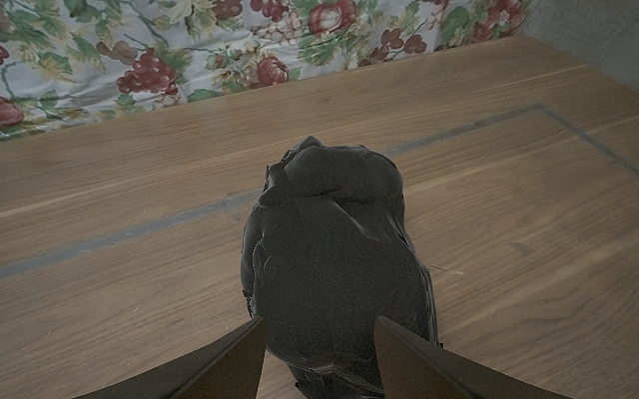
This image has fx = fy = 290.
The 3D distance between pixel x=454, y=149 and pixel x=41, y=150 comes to 67 cm.
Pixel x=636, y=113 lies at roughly 54 cm from the camera.
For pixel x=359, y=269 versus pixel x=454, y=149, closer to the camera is pixel x=359, y=269.
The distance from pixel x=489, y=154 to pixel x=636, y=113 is 33 cm.
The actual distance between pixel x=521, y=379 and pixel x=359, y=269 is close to 22 cm.
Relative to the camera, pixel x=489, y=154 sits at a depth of 47 cm.
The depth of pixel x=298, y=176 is 27 cm.
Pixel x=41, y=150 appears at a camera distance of 47 cm.
